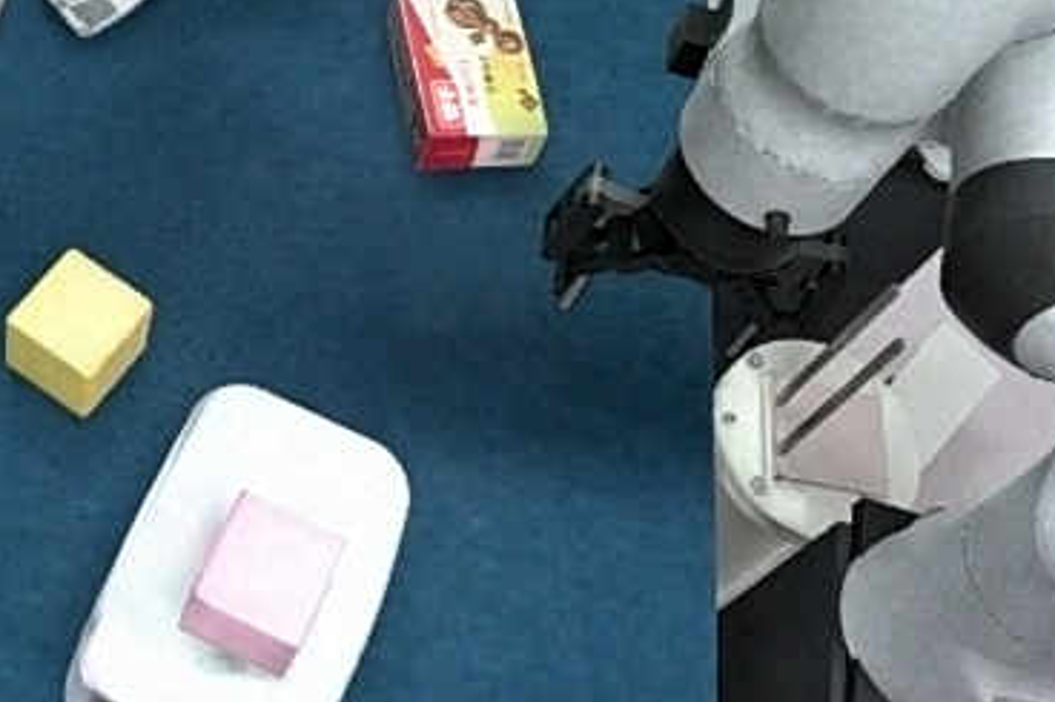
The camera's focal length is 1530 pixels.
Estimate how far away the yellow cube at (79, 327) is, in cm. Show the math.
Actual size ≈ 9.5 cm
Endpoints: (37, 386), (115, 278)
Size in pixels = √((115 − 37)² + (386 − 278)²) = 133 px
Distance from the camera = focal length × actual size ÷ size in pixels = 1530 × 9.5 ÷ 133 = 109.3 cm
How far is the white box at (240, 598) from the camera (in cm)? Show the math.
Actual size ≈ 15.8 cm
Endpoints: (123, 543), (360, 656)
Size in pixels = √((360 − 123)² + (656 − 543)²) = 263 px
Distance from the camera = focal length × actual size ÷ size in pixels = 1530 × 15.8 ÷ 263 = 91.9 cm
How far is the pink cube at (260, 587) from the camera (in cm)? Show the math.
Actual size ≈ 9.4 cm
Endpoints: (228, 652), (298, 514)
Size in pixels = √((298 − 228)² + (652 − 514)²) = 155 px
Distance from the camera = focal length × actual size ÷ size in pixels = 1530 × 9.4 ÷ 155 = 92.8 cm
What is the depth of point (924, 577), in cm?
101.3
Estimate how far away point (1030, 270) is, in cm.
53.8
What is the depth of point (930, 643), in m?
1.010
